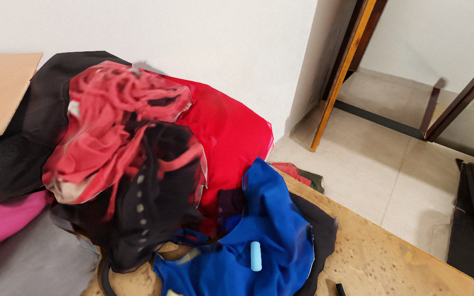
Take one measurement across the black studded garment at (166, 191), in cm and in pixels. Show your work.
Real span ≈ 14.7 cm
Endpoints: (104, 248), (205, 157)
Span in pixels = sqrt((205 - 104)^2 + (248 - 157)^2) = 136 px
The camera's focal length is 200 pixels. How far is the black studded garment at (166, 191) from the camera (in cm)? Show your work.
Depth = focal length * real span / span in pixels = 200 * 14.7 / 136 = 21.6 cm
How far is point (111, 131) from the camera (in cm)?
22.4
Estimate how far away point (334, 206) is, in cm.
28.7
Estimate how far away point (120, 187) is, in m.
0.213
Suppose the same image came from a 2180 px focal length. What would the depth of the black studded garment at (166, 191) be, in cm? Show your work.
Depth = focal length * real span / span in pixels = 2180 * 14.7 / 136 = 235.6 cm
